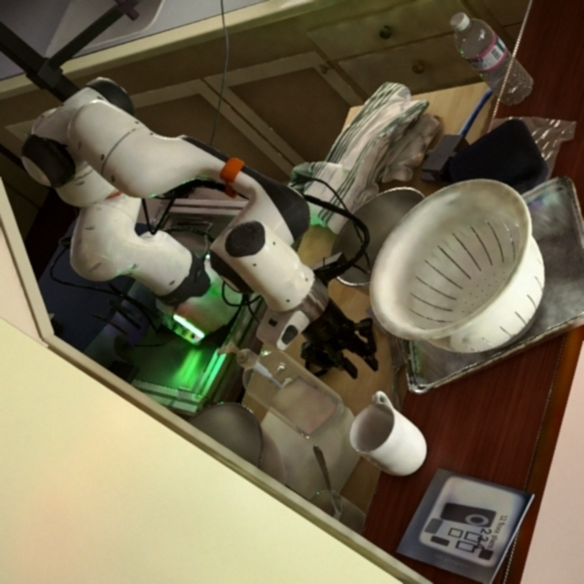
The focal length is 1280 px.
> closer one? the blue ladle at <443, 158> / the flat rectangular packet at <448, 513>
flat rectangular packet
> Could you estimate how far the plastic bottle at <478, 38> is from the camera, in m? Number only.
2.06
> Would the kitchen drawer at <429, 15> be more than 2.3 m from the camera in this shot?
Yes
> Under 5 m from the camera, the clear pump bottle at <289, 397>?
Yes
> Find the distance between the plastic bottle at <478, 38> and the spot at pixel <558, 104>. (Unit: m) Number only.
0.18
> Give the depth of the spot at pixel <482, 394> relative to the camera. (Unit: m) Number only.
1.88
